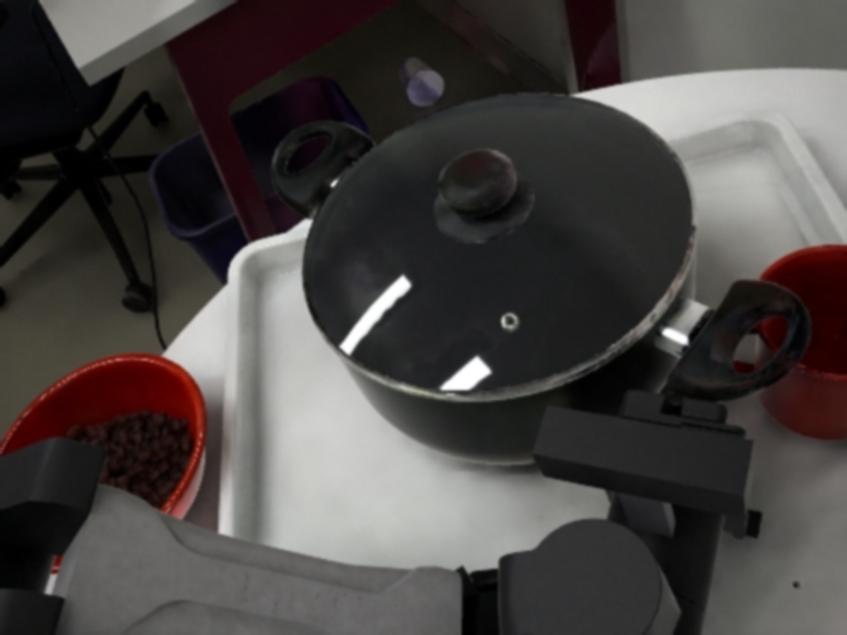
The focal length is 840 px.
Operator: Camera distance of the red bowl at (96, 392)? (Unit: centimeters)
Robot: I'd say 62.8 cm.
Operator: Camera distance of the cookware at (492, 263)? (Unit: centimeters)
Robot: I'd say 48.0 cm.
Operator: Camera distance of the dark beans at (171, 427)? (Unit: centimeters)
Robot: I'd say 61.9 cm.
Operator: Camera distance of the black pot at (682, 343)? (Unit: centimeters)
Robot: I'd say 45.4 cm.
Operator: The cookware at (492, 263): how wide? (Unit: centimeters)
Robot: 24.0 cm
